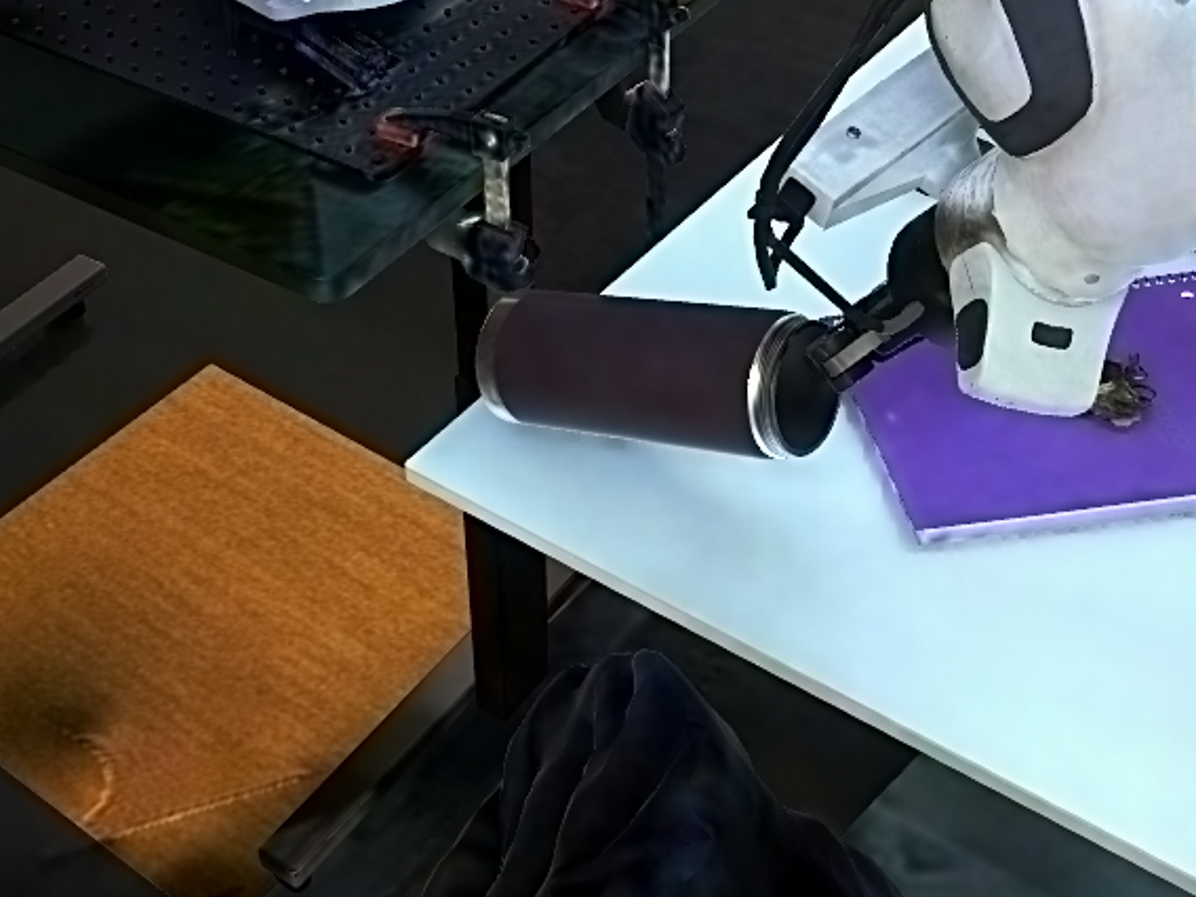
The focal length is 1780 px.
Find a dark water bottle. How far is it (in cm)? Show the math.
Pixel: (550, 369)
Edge pixels: (653, 444), (665, 299)
Size in the image = sqrt((665 - 653)^2 + (444 - 299)^2) = 145 px
True size: about 8.5 cm
Depth = focal length * true size / size in the image = 1780 * 8.5 / 145 = 104.3 cm
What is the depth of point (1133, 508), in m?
1.045
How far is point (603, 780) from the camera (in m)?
0.694
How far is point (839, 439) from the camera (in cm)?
112.2
